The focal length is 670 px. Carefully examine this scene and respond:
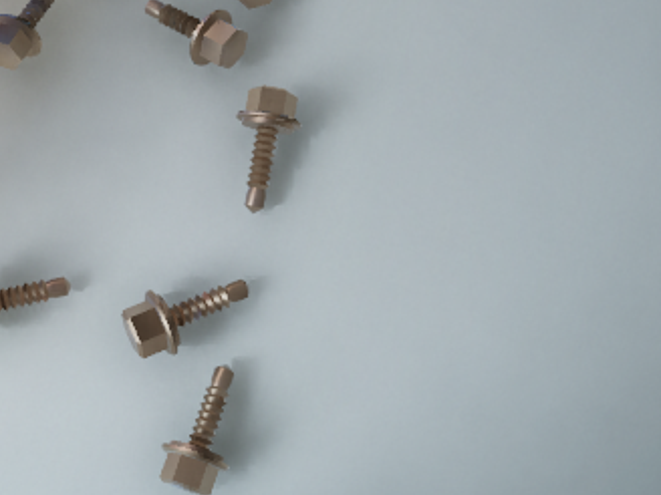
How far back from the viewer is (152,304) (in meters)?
0.100

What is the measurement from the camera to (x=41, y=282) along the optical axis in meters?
0.101

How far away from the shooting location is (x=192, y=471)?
0.095m

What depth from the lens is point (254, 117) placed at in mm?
108

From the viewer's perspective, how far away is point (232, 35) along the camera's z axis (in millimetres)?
110
